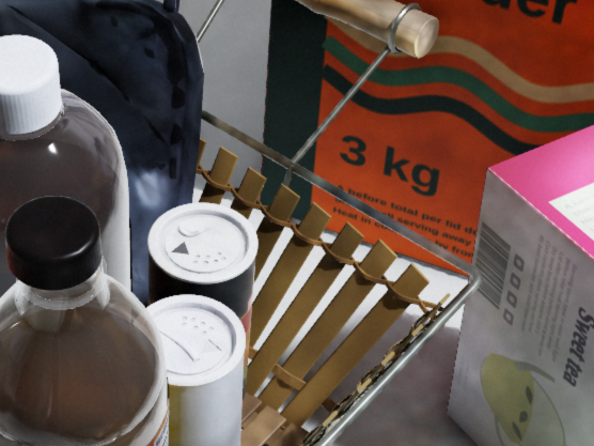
range the surface at x=541, y=303 to the surface at x=303, y=419: 0.12 m
range the surface at x=175, y=262 to the surface at x=494, y=173: 0.12 m
range the surface at x=368, y=219 to the surface at x=249, y=242: 0.15 m
camera-to-surface at x=494, y=173 distance: 0.59 m
the surface at x=368, y=219 minus the surface at x=175, y=262 depth: 0.15 m
depth to the surface at x=463, y=416: 0.68 m
